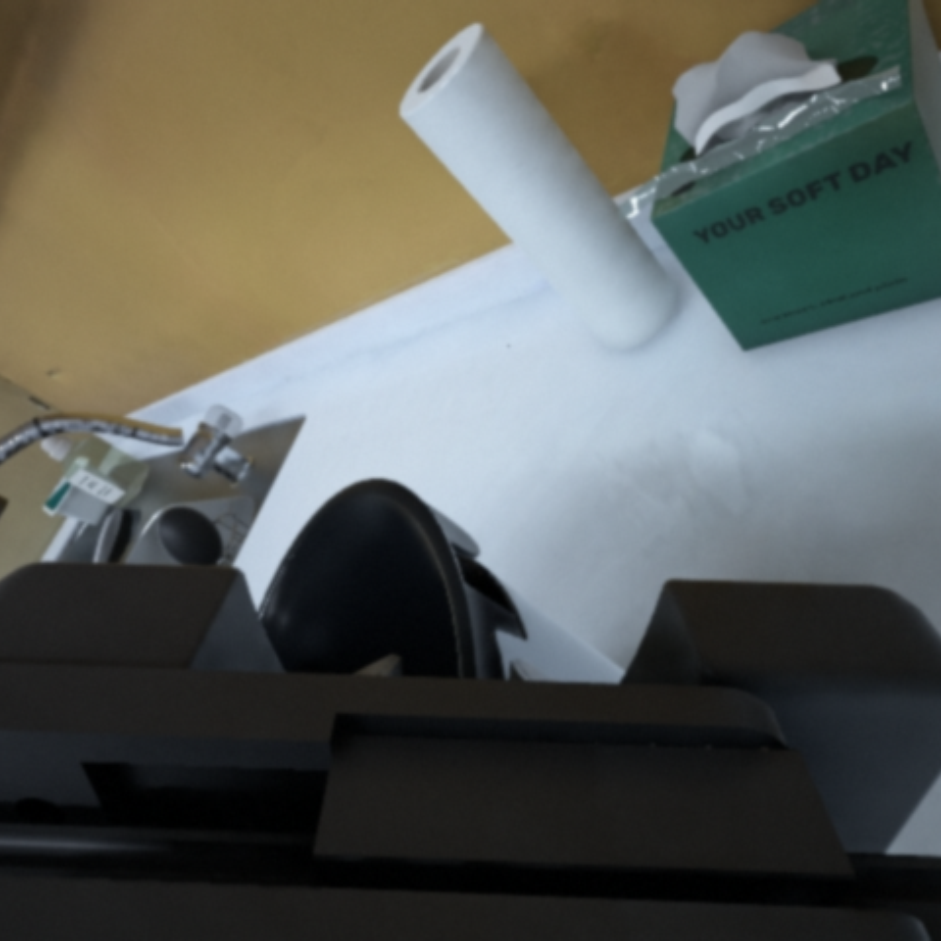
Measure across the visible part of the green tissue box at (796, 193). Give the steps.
Actual size ~ 15.4 cm
Opposite edges: (752, 31), (833, 327)
Size in pixels = sqrt((833 - 752)**2 + (327 - 31)**2) = 307 px
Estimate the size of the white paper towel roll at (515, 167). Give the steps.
Actual size ~ 22.3 cm
Opposite edges: (433, 58), (645, 340)
Size in pixels = sqrt((645 - 433)**2 + (340 - 58)**2) = 353 px
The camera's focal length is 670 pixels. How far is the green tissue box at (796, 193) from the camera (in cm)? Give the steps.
Depth = focal length * actual size / size in pixels = 670 * 15.4 / 307 = 33.6 cm
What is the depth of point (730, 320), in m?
0.391
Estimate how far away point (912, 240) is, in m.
0.317
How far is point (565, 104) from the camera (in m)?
0.460
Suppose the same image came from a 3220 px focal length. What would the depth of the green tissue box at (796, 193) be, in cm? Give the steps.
Depth = focal length * actual size / size in pixels = 3220 * 15.4 / 307 = 161.5 cm
